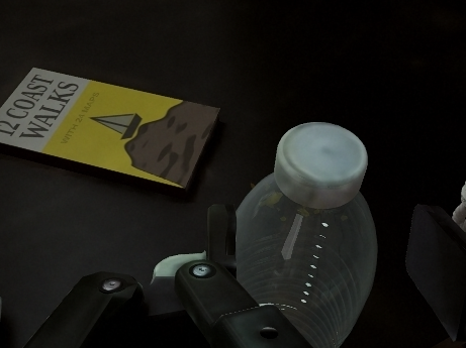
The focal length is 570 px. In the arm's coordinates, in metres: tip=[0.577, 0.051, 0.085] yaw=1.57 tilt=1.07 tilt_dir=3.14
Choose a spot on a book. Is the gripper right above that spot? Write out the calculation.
Book: at (20, 128)
Where the gripper would land: (301, 298)
Offset right in the image ~ -0.185 m
Offset up in the image ~ 0.229 m
Image right, in the arm's axes = (cos(yaw), sin(yaw)) = (cos(1.57), sin(1.57)) = (0.001, 1.000)
Image up, in the arm's axes = (-sin(yaw), cos(yaw)) = (-1.000, 0.001)
Move = offset right * image right + offset up * image up = -0.185 * (0.001, 1.000) + 0.229 * (-1.000, 0.001) = (-0.229, -0.185) m
Target = tip + move = (0.577, 0.051) + (-0.229, -0.185) = (0.348, -0.134) m
Length of the move = sqrt((-0.229)**2 + (-0.185)**2) = 0.294 m
Lined up (within 0.02 m)? 0.294 >= 0.02, so no
